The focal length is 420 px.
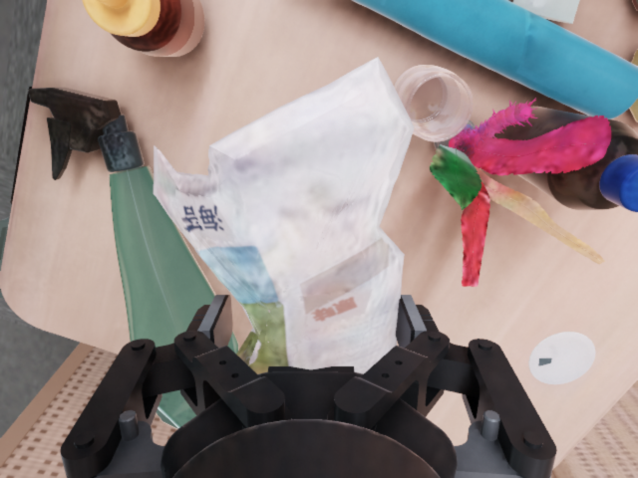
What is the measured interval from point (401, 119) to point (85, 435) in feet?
0.451

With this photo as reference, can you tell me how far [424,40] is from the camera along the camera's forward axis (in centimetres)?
35.4

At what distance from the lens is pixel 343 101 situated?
134 mm

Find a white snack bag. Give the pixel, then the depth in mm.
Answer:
[295,224], 153 mm

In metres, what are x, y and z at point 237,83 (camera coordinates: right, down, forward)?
(-0.070, -0.135, 0.368)

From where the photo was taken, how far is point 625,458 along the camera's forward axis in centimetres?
78.2

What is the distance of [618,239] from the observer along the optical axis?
427 millimetres

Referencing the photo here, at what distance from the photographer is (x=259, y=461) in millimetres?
82

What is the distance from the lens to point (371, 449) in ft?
0.284

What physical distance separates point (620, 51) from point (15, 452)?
1032mm

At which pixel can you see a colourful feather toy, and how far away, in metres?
[566, 152], 0.261 metres

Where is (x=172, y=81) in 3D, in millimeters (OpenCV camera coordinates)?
(-126, -137, 367)

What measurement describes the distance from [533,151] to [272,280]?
21.4cm

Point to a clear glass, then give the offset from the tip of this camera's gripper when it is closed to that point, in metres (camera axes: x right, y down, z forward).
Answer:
[432,103], offset (0.100, -0.152, 0.144)

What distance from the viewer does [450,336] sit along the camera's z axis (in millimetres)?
474

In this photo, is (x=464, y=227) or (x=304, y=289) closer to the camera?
(x=304, y=289)

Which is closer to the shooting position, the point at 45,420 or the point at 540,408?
the point at 540,408

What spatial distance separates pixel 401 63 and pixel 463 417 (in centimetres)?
41.8

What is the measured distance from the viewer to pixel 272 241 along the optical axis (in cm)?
15.7

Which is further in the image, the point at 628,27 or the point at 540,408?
the point at 540,408
